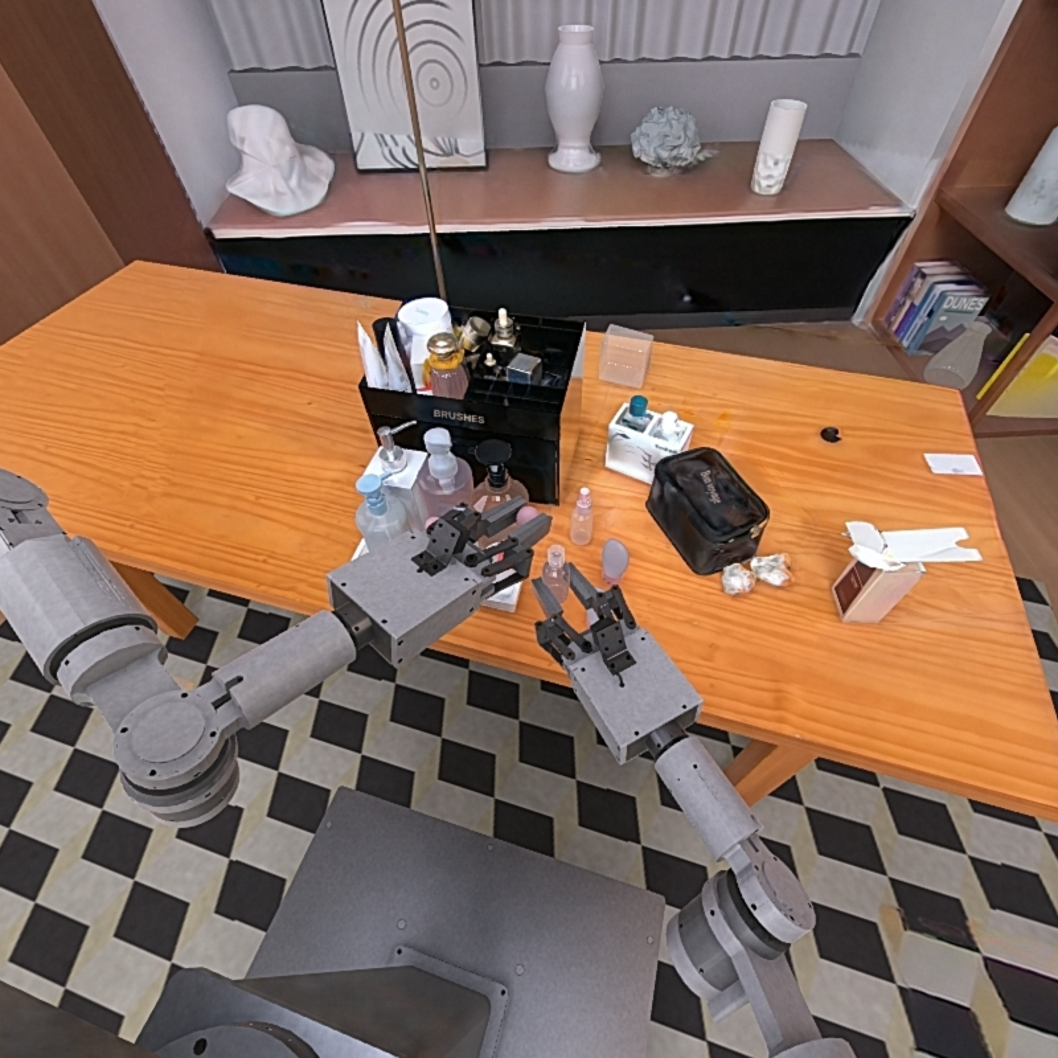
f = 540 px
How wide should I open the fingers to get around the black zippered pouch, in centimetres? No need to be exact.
14 cm
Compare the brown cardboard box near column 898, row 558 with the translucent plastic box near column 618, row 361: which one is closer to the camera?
the brown cardboard box
